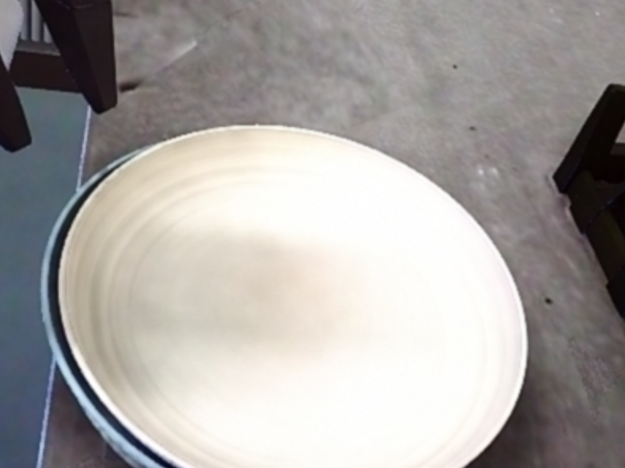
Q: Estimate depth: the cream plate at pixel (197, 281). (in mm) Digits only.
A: 347
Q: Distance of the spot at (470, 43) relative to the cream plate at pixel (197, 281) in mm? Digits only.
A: 349
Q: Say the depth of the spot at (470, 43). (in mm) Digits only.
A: 599
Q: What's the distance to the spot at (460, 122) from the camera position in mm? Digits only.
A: 523
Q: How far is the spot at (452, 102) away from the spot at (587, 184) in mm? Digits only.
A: 116
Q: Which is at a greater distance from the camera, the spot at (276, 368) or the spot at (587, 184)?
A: spot at (587, 184)
